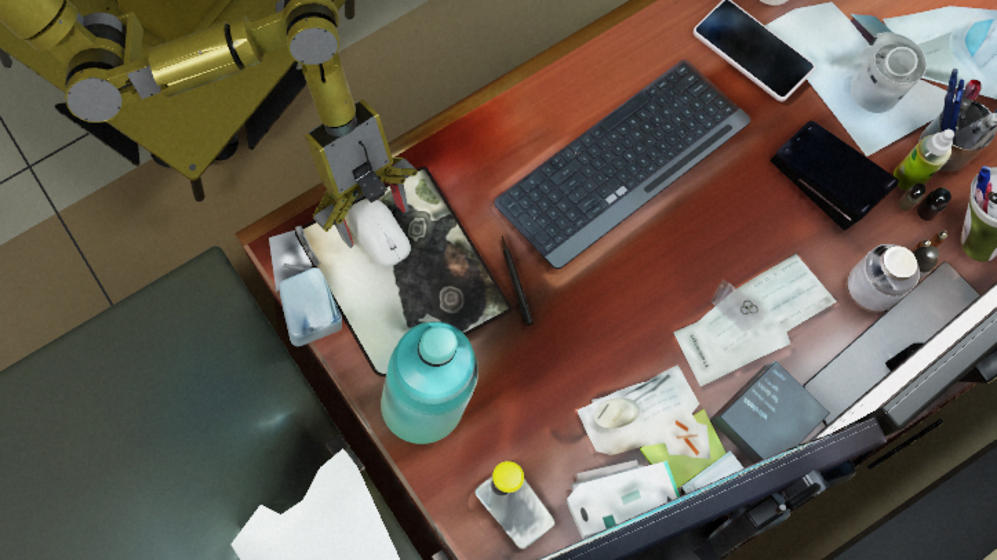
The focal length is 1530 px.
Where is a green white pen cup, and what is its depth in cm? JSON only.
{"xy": [985, 237], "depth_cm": 202.9}
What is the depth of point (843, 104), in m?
2.175
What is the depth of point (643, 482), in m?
1.937
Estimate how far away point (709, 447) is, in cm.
198.7
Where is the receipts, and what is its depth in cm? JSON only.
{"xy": [788, 284], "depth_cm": 207.4}
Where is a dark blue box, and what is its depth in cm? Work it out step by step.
Pixel: (770, 413)
Edges: (737, 448), (801, 384)
Span in the image = √((801 - 737)² + (448 - 384)²) = 91 px
True span ≈ 11.5 cm
Depth = focal length · true span / span in the image = 1530 · 11.5 / 91 = 193.4 cm
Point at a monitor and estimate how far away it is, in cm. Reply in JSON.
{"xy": [672, 534], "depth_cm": 157.6}
